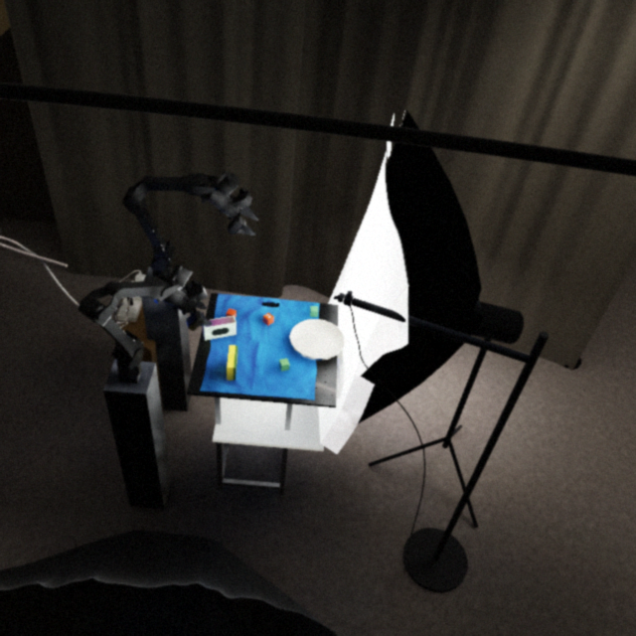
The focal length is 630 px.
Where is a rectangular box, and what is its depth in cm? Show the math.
Pixel: (220, 327)
Edge pixels: (202, 330), (236, 324)
Size in pixels = sqrt((236 - 202)^2 + (330 - 324)^2) = 35 px
Actual size: about 12.1 cm
Depth = focal length * actual size / size in pixels = 630 * 12.1 / 35 = 217.8 cm
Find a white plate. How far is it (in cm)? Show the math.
Pixel: (308, 337)
Edge pixels: (290, 339), (344, 339)
Size in pixels = 344 - 290 = 54 px
Actual size: about 20.0 cm
Depth = focal length * actual size / size in pixels = 630 * 20.0 / 54 = 233.3 cm
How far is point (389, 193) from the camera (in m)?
2.201
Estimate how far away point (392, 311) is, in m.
1.777
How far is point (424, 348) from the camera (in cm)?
229.5
